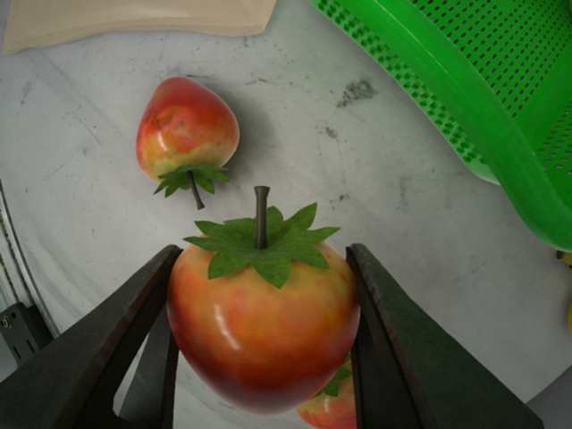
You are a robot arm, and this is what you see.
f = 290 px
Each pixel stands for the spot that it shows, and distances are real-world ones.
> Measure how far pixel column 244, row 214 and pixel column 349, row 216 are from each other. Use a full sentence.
Measured point to point, pixel column 244, row 214 and pixel column 349, row 216 are 68 millimetres apart.
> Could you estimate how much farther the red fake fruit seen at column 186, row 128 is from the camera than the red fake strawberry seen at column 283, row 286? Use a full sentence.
The red fake fruit seen at column 186, row 128 sits deeper in the scene than the red fake strawberry seen at column 283, row 286, by 72 millimetres.
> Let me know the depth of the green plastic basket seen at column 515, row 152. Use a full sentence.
The range from the camera to the green plastic basket seen at column 515, row 152 is 76 millimetres.
